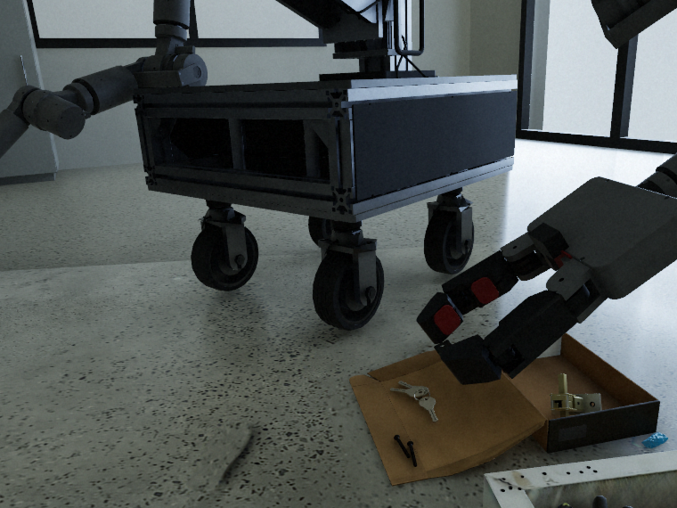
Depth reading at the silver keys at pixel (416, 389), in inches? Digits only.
28.3

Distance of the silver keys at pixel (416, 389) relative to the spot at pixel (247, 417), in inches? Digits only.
8.7

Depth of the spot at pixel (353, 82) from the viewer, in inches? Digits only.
27.8

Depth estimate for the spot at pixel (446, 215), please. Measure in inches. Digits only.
43.7

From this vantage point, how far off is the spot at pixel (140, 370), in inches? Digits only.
33.4

